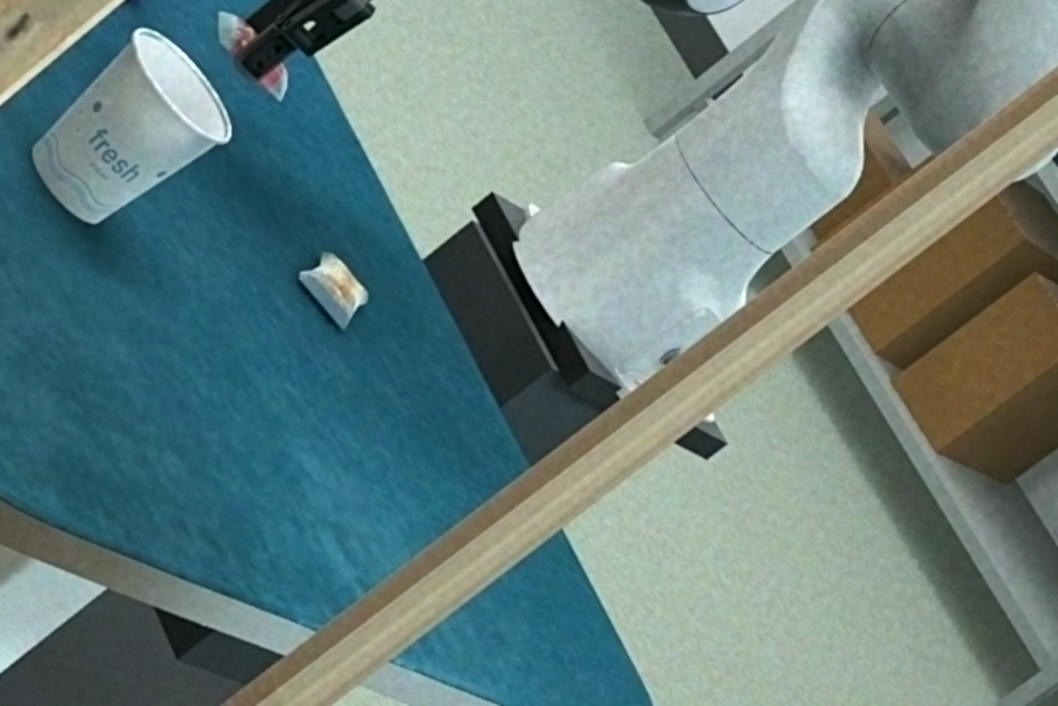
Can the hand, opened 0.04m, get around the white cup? No.
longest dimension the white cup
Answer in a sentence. The estimated length of the white cup is 0.11m.
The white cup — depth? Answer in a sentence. The distance from the camera to the white cup is 2.12m.
